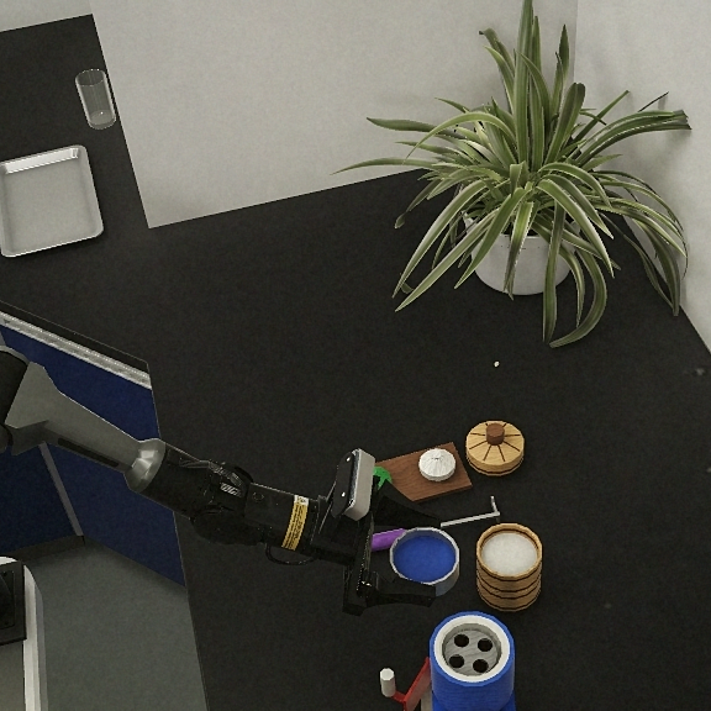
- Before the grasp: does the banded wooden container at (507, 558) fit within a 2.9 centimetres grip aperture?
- No
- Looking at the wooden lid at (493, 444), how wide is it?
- Maybe 7 centimetres.
